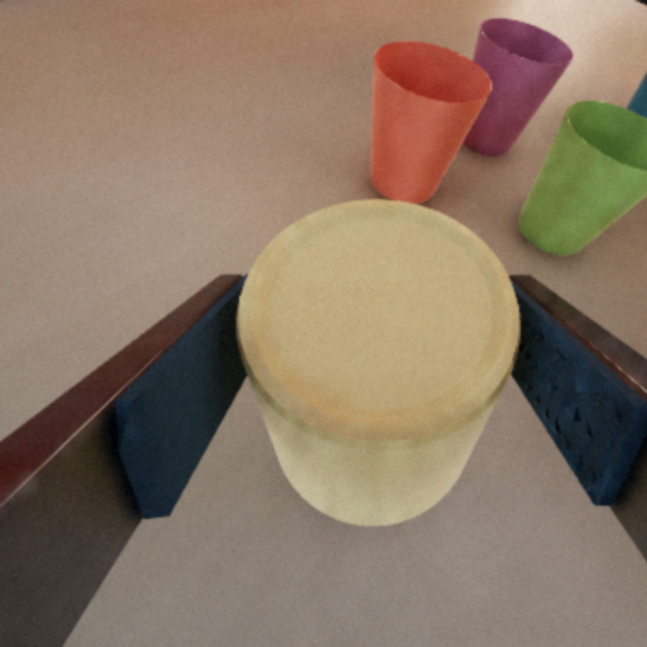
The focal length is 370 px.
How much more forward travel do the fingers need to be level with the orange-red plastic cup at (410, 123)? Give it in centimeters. 16.6 cm
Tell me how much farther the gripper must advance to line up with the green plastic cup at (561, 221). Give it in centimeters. 17.0 cm
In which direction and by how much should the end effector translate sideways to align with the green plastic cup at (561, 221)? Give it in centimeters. right by 13.0 cm
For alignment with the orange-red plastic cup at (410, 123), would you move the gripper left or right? right
